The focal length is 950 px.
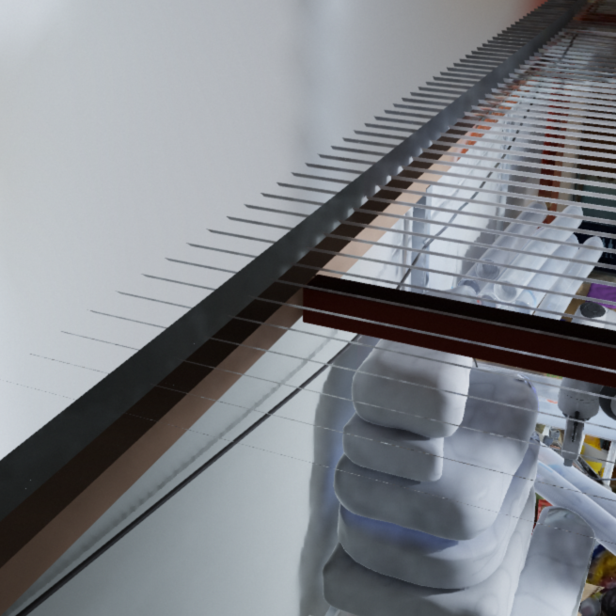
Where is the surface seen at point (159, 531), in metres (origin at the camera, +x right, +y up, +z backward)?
(-0.211, -0.318, -1.337)

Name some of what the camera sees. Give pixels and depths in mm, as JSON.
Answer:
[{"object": "white bag", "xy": [562, 572], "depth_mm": 2132}]

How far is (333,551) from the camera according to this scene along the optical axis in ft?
6.871

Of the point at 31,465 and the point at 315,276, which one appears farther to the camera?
the point at 315,276

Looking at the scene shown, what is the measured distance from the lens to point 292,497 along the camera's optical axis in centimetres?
182.6

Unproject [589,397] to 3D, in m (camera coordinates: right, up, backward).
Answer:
(0.596, -0.190, -2.000)

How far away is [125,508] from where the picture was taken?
1.236 metres

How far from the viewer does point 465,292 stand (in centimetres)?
218.0

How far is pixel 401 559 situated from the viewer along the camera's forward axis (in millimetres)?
1947

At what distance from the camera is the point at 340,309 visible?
1522 mm

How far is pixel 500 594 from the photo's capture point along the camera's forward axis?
1.961 meters

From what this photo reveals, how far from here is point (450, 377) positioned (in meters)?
1.831

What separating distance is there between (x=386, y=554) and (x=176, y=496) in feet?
2.406

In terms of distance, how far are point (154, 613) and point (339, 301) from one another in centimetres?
55.1

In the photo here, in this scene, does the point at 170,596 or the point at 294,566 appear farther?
the point at 294,566

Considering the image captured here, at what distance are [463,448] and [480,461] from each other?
55 mm

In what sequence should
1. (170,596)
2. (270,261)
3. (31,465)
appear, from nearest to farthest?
1. (31,465)
2. (170,596)
3. (270,261)

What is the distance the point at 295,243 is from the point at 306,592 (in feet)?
2.720
